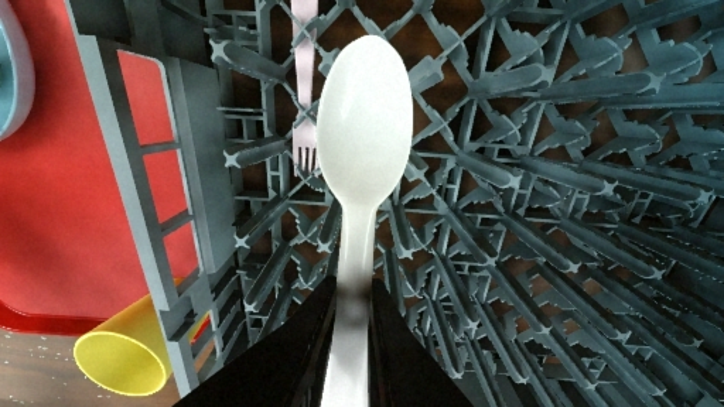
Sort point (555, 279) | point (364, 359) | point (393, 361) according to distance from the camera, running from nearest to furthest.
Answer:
point (393, 361) < point (364, 359) < point (555, 279)

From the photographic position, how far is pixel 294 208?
9.00 inches

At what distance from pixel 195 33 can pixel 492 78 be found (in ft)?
0.721

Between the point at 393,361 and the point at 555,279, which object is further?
the point at 555,279

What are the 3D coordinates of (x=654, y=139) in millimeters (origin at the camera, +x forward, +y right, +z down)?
(178, 216, -48)

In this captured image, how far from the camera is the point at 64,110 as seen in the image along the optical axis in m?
0.216

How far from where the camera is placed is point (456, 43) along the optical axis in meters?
0.160

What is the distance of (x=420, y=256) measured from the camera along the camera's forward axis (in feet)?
0.855

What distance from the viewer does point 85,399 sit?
364mm

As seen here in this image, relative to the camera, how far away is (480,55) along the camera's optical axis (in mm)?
185

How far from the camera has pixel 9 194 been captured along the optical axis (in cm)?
24.4

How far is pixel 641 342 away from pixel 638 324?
63 millimetres

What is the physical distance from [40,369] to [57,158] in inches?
13.57

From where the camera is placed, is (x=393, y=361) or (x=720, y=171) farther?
(x=720, y=171)

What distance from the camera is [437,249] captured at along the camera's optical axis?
0.252 metres

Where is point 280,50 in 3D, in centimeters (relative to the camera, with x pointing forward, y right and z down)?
(19.7, -6.7, -12.5)

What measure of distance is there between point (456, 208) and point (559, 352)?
6.14 inches
